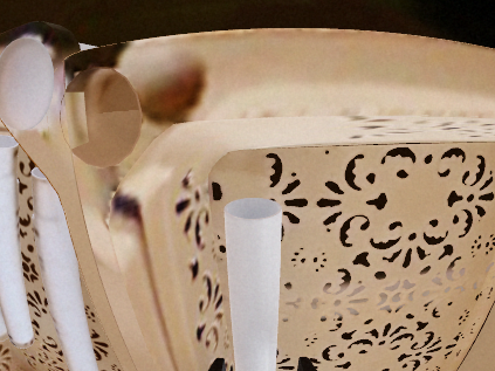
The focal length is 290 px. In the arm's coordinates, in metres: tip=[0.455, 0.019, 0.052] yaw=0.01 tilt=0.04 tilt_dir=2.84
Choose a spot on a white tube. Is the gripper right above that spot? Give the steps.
White tube: at (1, 212)
Spot straight below the gripper: (261, 356)
Gap right in the picture ≈ -0.115 m
Gap up in the picture ≈ 0.056 m
Picture right, in the arm's axes = (cos(yaw), sin(yaw)) = (cos(0.01), sin(0.01)) = (1.000, 0.010)
Picture up, in the arm's axes = (-sin(yaw), cos(yaw)) = (-0.010, 1.000)
Move = gap right × picture right + gap up × picture up = -0.115 × (1.000, 0.010) + 0.056 × (-0.010, 1.000) = (-0.116, 0.055) m
Goal = tip + move = (0.455, 0.019) + (-0.116, 0.055) = (0.339, 0.074) m
Distance to move = √((-0.116)² + 0.055²) = 0.128 m
Lined up (within 0.02 m)? 0.128 ≥ 0.02, so no
